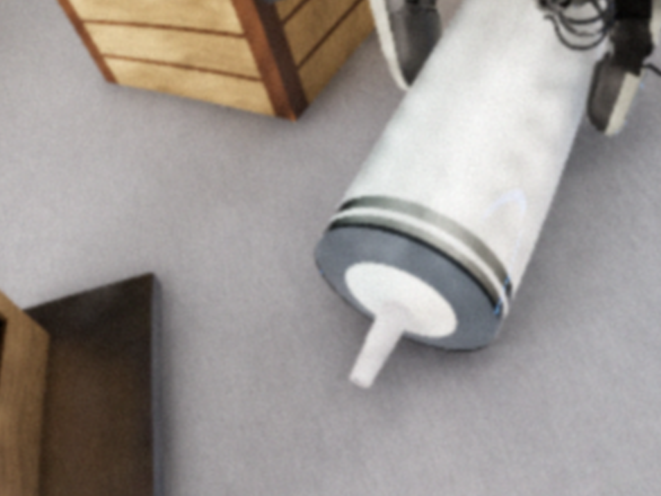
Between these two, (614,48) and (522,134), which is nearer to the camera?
(522,134)

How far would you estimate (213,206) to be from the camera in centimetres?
30.1

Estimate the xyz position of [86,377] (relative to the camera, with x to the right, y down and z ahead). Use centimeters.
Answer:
(-10.1, 5.2, 24.5)

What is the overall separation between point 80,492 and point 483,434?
15.2cm

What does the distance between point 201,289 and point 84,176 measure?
120 mm

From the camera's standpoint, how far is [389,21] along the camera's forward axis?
26.5 cm

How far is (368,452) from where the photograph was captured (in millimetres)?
215

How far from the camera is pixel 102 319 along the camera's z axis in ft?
0.857

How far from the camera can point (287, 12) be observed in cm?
28.9

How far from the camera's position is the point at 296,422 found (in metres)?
0.227

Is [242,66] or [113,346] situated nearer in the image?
[113,346]

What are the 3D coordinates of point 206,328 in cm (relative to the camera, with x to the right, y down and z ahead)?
(-5.2, 3.3, 26.0)

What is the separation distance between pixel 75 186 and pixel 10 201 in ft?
0.155

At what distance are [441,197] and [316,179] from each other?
0.116 metres

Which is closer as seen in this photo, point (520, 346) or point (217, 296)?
point (520, 346)

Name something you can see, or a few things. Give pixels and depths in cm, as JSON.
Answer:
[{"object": "syringe", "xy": [465, 201], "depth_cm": 19.1}]

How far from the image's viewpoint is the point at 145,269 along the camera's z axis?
0.287 meters

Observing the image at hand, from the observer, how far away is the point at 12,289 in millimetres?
299
